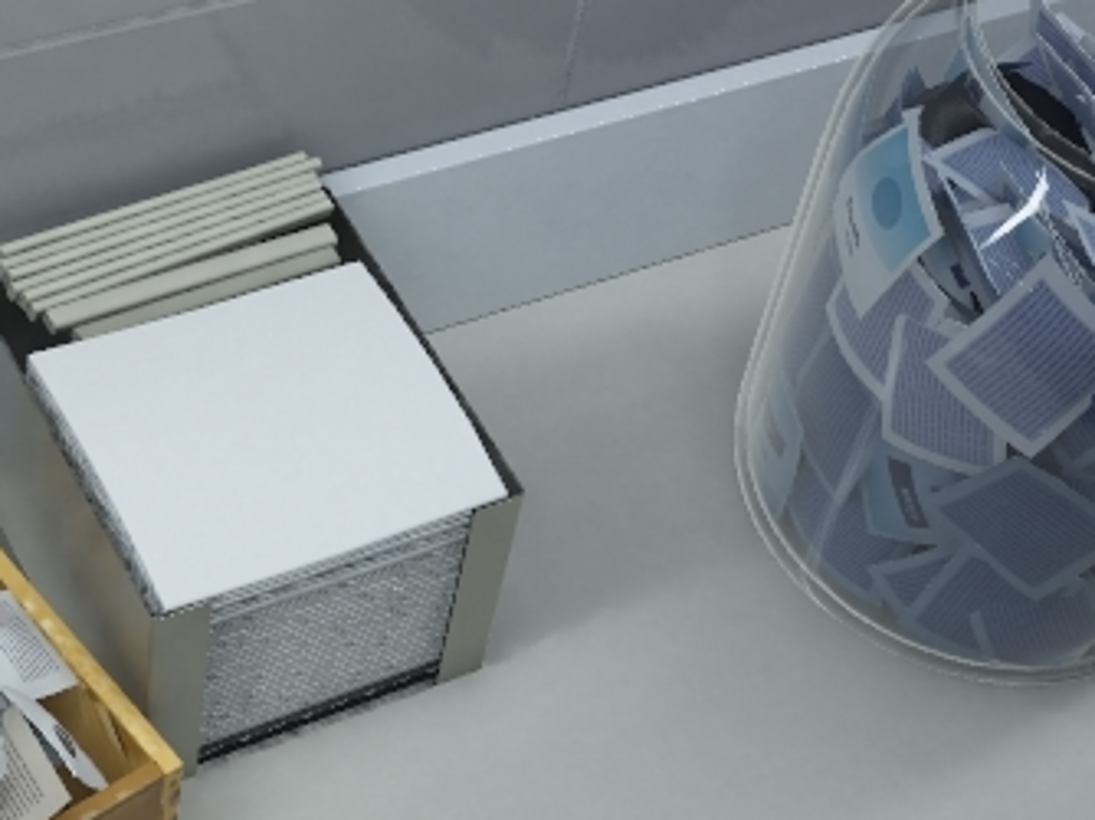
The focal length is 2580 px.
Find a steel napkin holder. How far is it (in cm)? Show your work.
Location: (316, 487)
Edges: (80, 220), (379, 698)
Size in pixels = sqrt((379 - 80)^2 + (698 - 220)^2) = 564 px
True size: about 20.8 cm
Distance = focal length * true size / size in pixels = 2580 * 20.8 / 564 = 95.1 cm
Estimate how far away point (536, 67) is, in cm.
102.2
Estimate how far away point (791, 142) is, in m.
1.135
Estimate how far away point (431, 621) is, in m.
0.957
